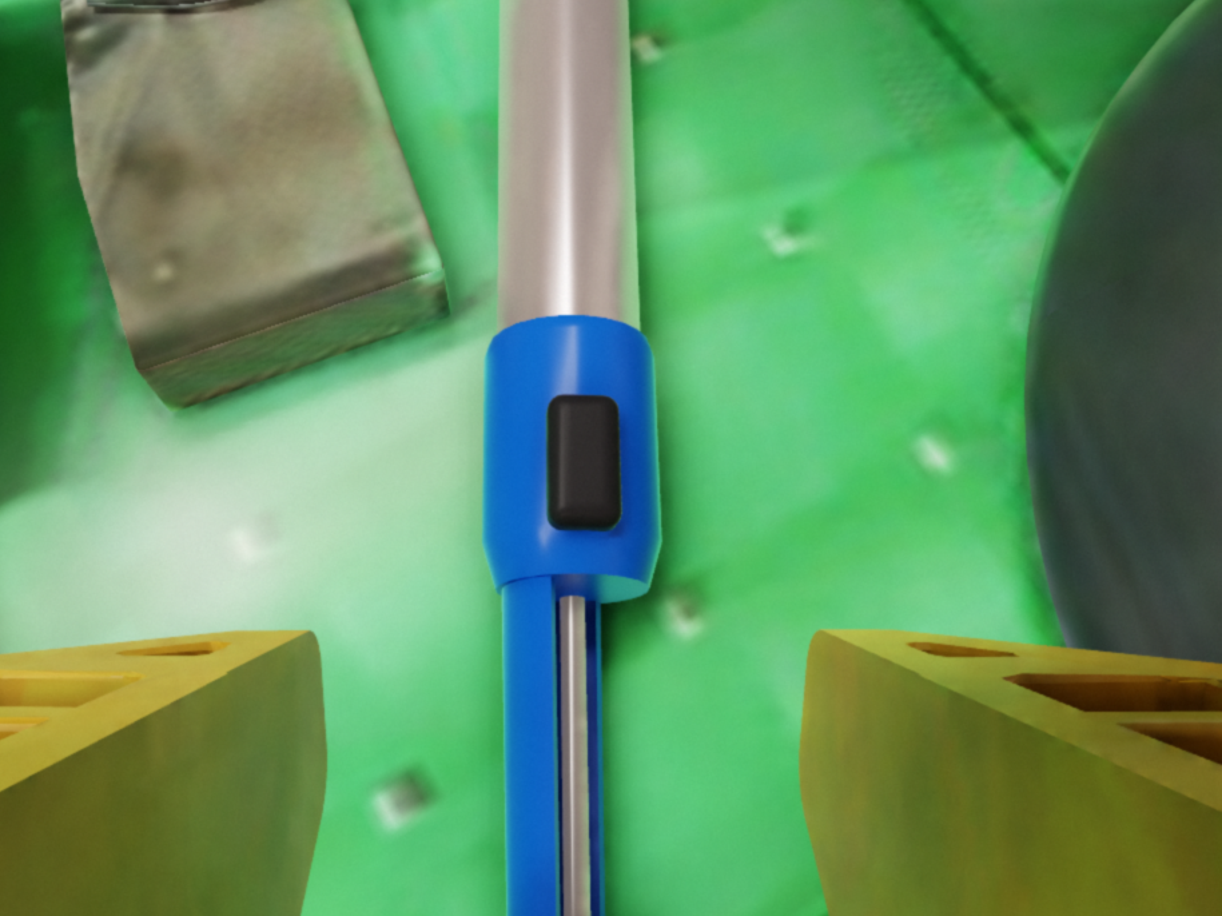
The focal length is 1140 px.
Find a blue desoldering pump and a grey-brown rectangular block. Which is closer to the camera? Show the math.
Blue desoldering pump: pixel (548, 437), depth ≈ 14.0 cm
Grey-brown rectangular block: pixel (198, 106), depth ≈ 16.6 cm
Depths: 14.0 < 16.6
Closer: blue desoldering pump
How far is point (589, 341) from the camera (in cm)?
14.7
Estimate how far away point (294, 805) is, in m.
0.078
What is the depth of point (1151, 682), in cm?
6.2
